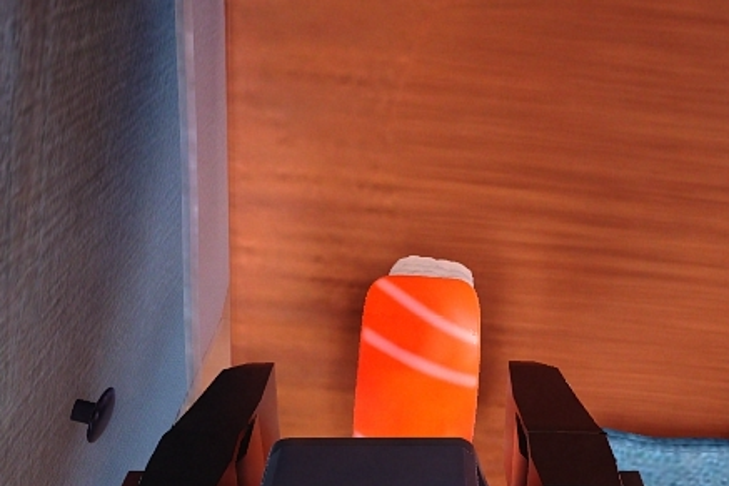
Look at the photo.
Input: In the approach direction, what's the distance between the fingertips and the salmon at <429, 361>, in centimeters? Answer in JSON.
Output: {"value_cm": 0.6}
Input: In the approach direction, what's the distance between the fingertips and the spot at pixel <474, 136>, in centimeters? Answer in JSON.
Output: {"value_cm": 3.5}
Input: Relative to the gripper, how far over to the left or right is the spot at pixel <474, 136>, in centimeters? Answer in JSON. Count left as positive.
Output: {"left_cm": -1.9}
